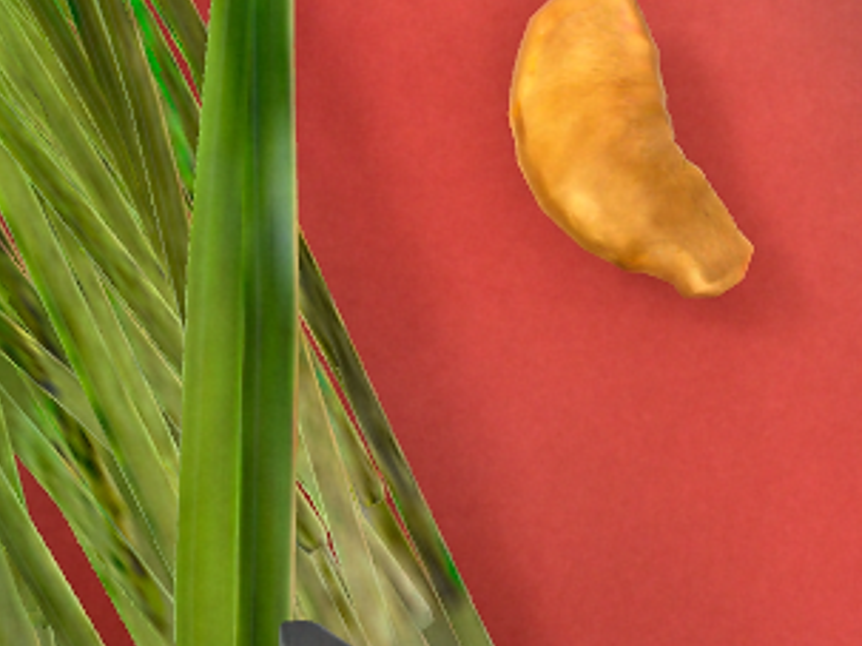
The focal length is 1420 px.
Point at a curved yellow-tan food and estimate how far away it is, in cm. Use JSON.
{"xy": [615, 160], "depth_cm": 18.7}
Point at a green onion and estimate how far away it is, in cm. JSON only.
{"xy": [243, 300], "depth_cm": 10.9}
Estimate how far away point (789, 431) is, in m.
0.20
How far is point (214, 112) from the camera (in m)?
0.11
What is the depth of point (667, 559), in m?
0.19
